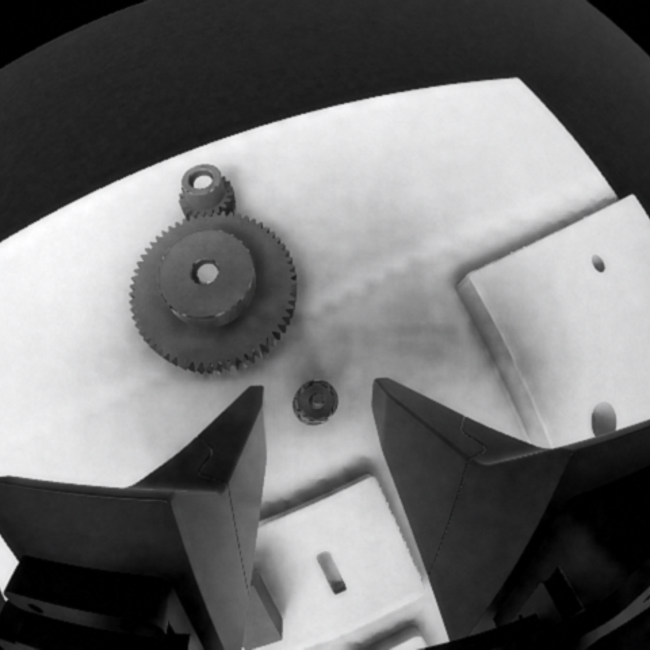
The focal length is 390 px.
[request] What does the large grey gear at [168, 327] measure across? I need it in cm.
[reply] 6.2 cm.
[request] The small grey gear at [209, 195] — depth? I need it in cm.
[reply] 13.9 cm.
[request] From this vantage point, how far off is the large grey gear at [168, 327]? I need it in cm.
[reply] 13.3 cm.
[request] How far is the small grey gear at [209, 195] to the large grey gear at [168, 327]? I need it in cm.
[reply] 5.1 cm.
